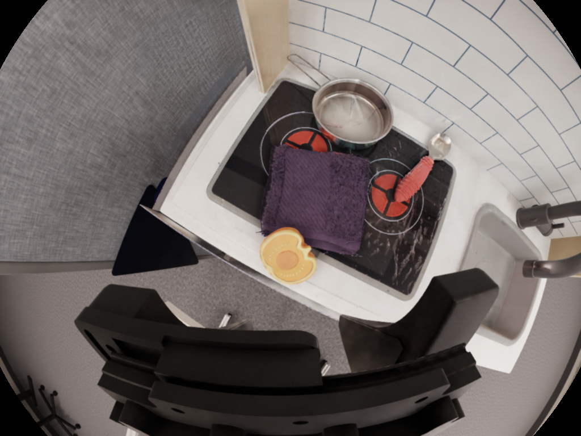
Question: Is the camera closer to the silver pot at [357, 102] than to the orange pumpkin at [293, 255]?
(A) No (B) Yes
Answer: (A)

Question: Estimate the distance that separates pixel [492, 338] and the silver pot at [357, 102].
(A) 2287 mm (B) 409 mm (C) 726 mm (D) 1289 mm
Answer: (B)

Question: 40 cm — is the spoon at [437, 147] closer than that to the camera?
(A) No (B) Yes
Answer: (B)

